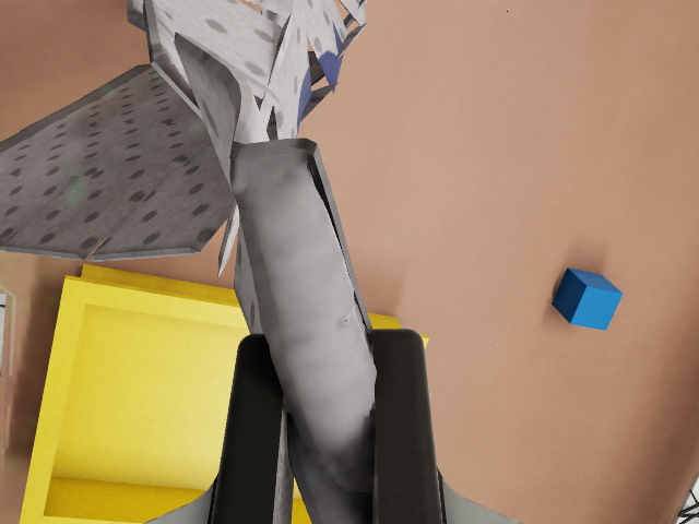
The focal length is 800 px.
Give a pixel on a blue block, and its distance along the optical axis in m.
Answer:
(591, 292), 0.908 m

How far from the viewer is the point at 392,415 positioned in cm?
8.7

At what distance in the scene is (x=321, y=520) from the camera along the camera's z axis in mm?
97

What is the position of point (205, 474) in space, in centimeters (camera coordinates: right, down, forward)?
(-17.1, 25.2, 95.4)

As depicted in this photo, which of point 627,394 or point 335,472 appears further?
point 627,394

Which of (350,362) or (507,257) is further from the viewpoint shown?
(507,257)

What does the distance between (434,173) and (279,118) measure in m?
0.512

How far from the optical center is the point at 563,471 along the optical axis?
1.087m

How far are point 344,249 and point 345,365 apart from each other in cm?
1.7

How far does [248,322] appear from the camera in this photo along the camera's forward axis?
0.264 m

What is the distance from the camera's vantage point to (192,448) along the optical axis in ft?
3.066

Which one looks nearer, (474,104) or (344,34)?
(344,34)

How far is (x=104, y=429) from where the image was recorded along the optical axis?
0.898 m

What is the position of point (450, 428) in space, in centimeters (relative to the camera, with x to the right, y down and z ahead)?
(12.7, 21.0, 101.2)

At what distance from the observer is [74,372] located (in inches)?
33.89

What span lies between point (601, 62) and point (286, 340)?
2.746 ft

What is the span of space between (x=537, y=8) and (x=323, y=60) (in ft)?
1.485

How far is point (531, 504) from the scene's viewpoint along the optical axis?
110.0 centimetres

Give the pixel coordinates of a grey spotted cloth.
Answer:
(229,147)
